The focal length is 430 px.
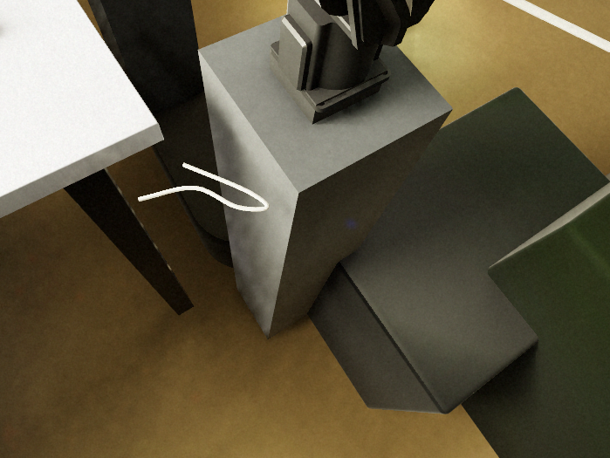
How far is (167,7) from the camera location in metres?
0.694

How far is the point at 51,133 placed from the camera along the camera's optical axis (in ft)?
0.909

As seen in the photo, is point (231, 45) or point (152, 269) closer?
point (231, 45)

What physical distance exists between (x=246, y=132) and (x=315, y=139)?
5.4 centimetres

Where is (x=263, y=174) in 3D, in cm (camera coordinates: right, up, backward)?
(-3.3, 4.3, -33.3)

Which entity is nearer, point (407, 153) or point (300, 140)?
point (300, 140)

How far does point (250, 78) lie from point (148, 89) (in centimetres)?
59.4

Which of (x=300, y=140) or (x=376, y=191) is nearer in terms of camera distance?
(x=300, y=140)

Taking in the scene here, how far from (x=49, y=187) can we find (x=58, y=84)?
0.075 metres

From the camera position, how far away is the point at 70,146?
0.275 metres

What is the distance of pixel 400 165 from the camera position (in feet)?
1.216

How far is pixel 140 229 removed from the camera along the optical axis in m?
0.529

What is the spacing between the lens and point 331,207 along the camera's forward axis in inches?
14.03

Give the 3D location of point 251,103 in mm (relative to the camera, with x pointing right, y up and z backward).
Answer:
(-38, 91, -306)

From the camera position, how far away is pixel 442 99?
0.326m

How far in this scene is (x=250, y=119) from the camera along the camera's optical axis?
0.986 ft

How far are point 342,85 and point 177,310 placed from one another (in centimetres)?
76.0
